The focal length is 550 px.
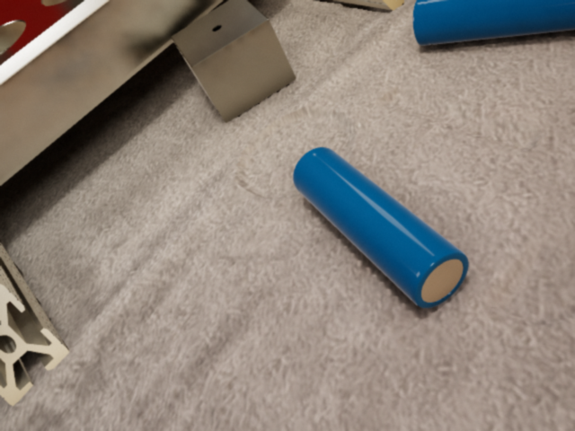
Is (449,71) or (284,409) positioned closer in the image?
(284,409)

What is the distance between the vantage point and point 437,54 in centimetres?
22.0

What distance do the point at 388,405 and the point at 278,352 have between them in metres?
0.04

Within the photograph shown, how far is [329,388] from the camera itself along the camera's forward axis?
0.483 feet

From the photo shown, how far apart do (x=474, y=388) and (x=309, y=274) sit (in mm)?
61

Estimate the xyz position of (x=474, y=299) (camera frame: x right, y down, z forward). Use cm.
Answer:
(5.0, 2.3, 14.7)

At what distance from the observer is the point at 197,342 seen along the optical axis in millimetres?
175

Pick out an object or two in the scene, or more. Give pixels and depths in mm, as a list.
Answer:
- silver metal block (258, 69): 237 mm

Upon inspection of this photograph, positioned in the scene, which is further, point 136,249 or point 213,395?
point 136,249

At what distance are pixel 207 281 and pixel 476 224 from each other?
0.296 ft

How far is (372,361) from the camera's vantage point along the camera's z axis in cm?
14.7

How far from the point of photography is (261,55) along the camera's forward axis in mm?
234

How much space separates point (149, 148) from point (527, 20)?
0.17 metres

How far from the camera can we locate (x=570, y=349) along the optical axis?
0.426 feet

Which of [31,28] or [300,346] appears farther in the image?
[31,28]

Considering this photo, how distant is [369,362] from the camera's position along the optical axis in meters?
0.15

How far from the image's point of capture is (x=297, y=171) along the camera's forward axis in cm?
18.2

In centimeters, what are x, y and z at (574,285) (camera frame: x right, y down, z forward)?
(7.4, 1.8, 14.0)
